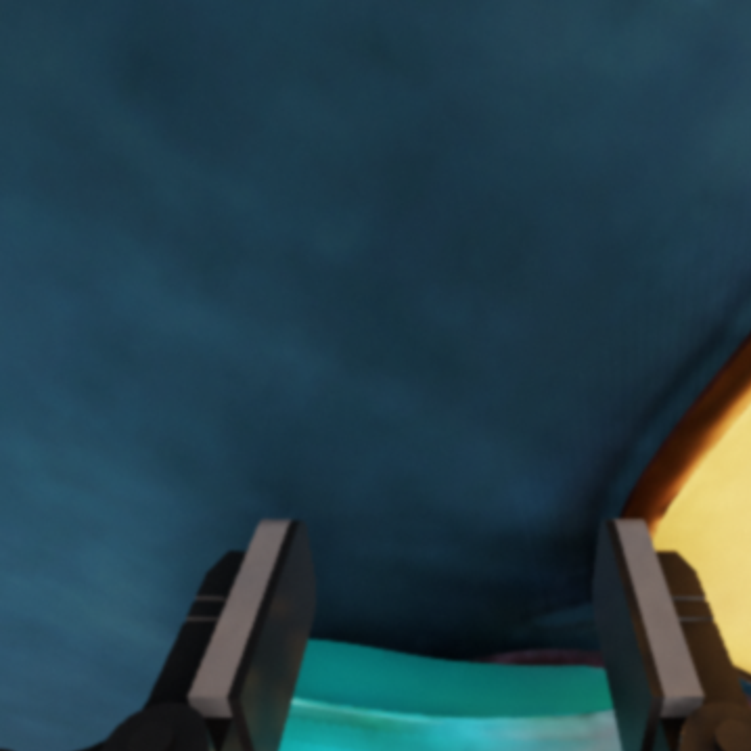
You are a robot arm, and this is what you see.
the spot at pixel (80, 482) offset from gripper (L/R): Left by 7.1 centimetres.
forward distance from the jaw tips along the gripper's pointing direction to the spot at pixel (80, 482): 1.7 centimetres.
